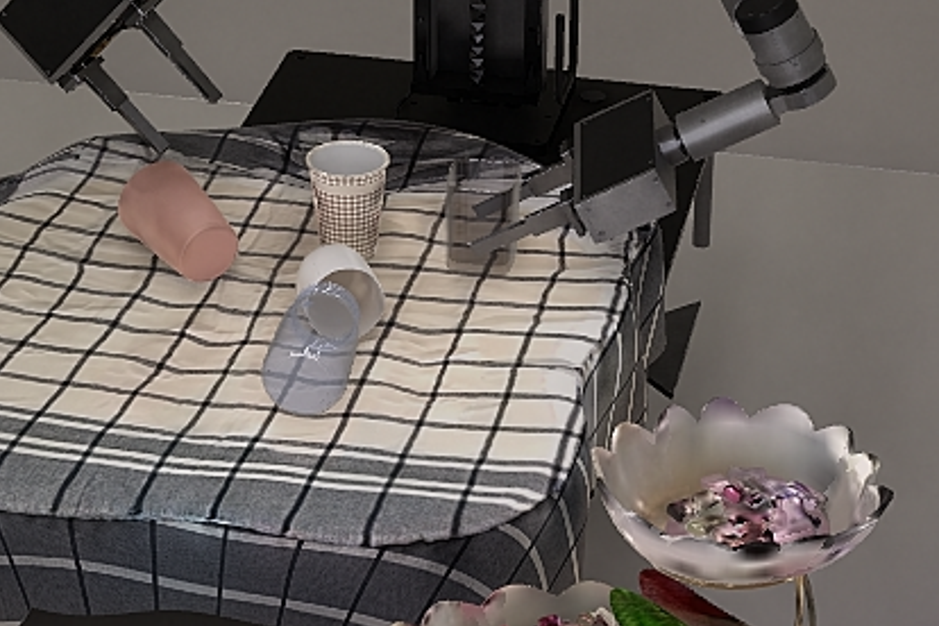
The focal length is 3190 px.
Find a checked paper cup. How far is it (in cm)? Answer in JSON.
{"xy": [336, 164], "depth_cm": 283.2}
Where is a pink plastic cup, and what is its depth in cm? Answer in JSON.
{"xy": [168, 196], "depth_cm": 278.8}
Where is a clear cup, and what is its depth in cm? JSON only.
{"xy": [486, 214], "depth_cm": 276.4}
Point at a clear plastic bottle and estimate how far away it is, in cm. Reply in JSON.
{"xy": [305, 352], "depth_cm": 254.9}
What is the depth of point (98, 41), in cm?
273.2
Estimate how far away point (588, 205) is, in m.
2.701
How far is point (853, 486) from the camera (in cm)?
218.8
